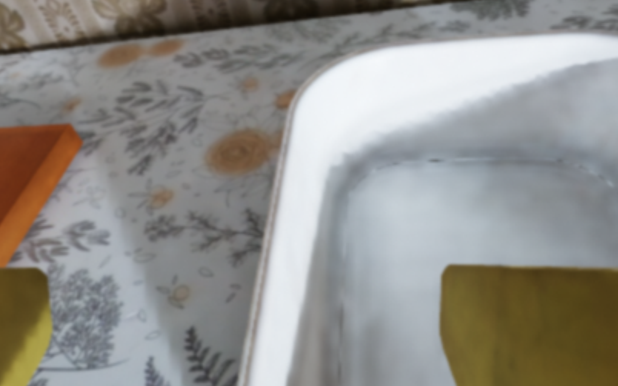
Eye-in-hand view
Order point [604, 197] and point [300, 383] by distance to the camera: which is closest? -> point [300, 383]
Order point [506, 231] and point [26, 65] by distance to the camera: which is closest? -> point [506, 231]
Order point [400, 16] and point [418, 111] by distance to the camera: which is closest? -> point [418, 111]
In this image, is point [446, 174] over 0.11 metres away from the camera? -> yes
